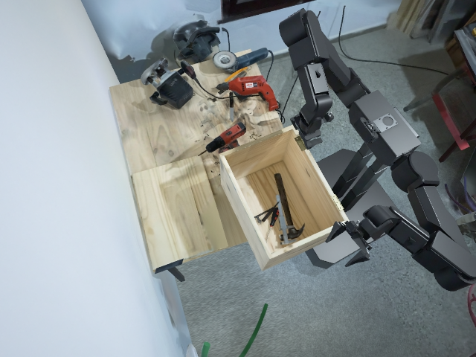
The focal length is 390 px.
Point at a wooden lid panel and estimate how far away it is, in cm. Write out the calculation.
Location: (165, 205)
Edges: (163, 165), (190, 258)
Span in the image = sqrt((190 - 163)^2 + (258 - 165)^2) = 97 px
Actual span: about 47.2 cm
Distance from the camera = focal length * actual span / span in the image = 390 * 47.2 / 97 = 189.8 cm
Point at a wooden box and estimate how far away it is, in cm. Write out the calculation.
Location: (265, 155)
Edges: (255, 139), (307, 250)
Span in the image = sqrt((307 - 255)^2 + (250 - 139)^2) = 123 px
Actual span: about 49.2 cm
Distance from the camera = focal length * actual span / span in the image = 390 * 49.2 / 123 = 156.0 cm
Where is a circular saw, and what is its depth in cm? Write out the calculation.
Location: (209, 40)
Edges: (180, 52), (210, 26)
Span in the image = sqrt((210 - 180)^2 + (52 - 26)^2) = 40 px
Actual span: about 23.1 cm
Distance from the camera = focal length * actual span / span in the image = 390 * 23.1 / 40 = 225.2 cm
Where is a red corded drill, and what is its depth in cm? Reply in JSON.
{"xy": [259, 82], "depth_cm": 200.2}
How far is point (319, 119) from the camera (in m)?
1.323
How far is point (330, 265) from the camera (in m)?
2.353
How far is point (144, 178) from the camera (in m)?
1.845
